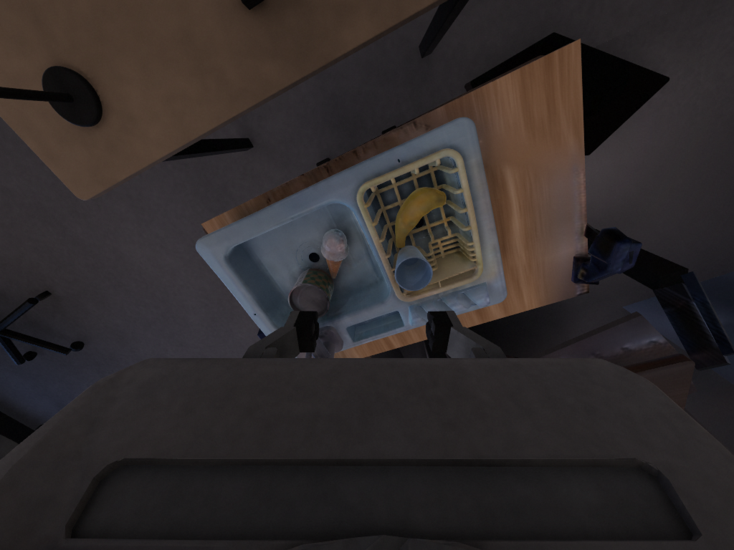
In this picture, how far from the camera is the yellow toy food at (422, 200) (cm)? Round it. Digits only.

33

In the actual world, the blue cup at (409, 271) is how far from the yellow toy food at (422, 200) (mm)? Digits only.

104

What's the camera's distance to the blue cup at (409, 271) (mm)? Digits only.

378

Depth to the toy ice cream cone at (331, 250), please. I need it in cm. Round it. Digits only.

37

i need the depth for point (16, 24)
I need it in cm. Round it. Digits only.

33

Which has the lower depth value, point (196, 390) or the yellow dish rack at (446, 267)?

point (196, 390)

